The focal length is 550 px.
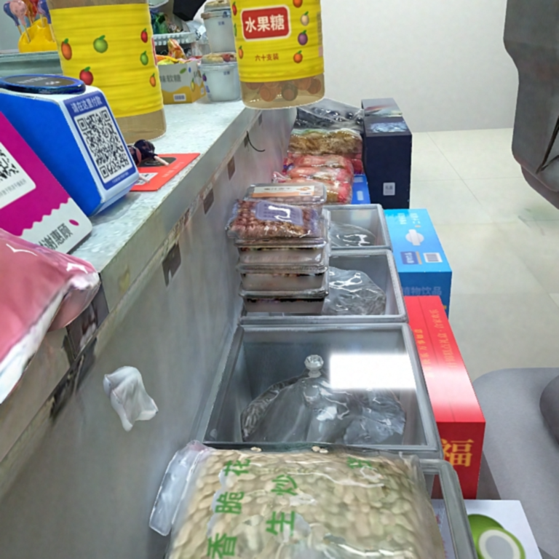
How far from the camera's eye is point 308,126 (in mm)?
2133

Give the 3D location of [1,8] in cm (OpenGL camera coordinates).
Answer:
(-100.7, 98.0, -200.1)

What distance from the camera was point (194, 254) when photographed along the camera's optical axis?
27.51 inches

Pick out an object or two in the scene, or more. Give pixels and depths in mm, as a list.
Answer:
- stacked food container [308,299]: 925 mm
- stacked food containers [306,250]: 886 mm
- dark blue box [381,106]: 2243 mm
- lollipop jar [290,49]: 782 mm

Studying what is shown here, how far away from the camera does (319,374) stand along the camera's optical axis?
772 mm

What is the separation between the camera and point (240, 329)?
90.4 cm

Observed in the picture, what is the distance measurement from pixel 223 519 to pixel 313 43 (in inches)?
25.14

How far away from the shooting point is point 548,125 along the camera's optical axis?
0.750 m

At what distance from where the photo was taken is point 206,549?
49.0 cm

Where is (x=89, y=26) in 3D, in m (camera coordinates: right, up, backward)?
(-0.244, 0.325, -0.711)

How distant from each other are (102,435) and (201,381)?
0.305 meters

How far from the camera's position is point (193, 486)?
0.554 meters

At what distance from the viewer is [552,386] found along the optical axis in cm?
110.5

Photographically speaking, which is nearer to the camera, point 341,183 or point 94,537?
point 94,537

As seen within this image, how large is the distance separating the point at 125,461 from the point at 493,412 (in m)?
0.921

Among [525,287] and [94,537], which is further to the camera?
[525,287]

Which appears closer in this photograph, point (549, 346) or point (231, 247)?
point (231, 247)

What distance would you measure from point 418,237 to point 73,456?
1.101m
